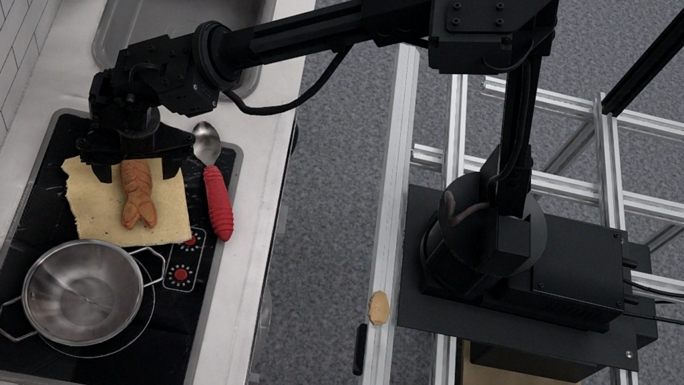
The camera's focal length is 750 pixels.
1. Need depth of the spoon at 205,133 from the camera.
~78.7 cm.
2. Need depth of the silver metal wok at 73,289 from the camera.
~68.3 cm.
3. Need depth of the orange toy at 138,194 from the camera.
~71.7 cm.
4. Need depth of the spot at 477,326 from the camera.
~75.1 cm.
